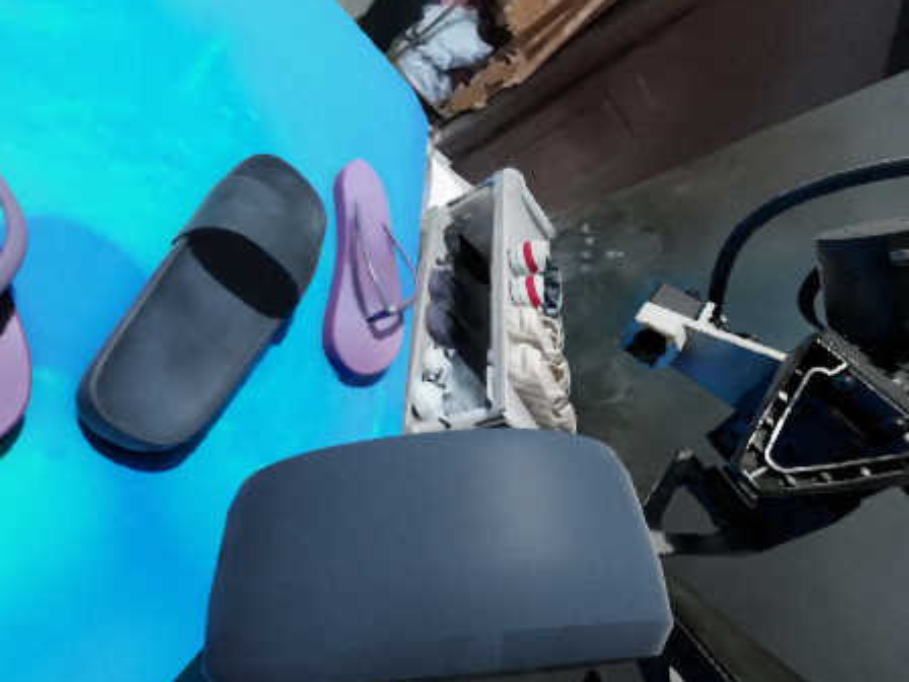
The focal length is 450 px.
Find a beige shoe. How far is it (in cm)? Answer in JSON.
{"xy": [520, 374], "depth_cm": 71.8}
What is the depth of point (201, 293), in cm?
31.0
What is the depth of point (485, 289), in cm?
134.8
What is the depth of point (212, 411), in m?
0.280
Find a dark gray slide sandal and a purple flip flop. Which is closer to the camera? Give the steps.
Dark gray slide sandal: at (382, 547), depth ≈ 5.2 cm
Purple flip flop: at (360, 260), depth ≈ 45.3 cm
Compare the depths: 5.2 < 45.3
Answer: dark gray slide sandal
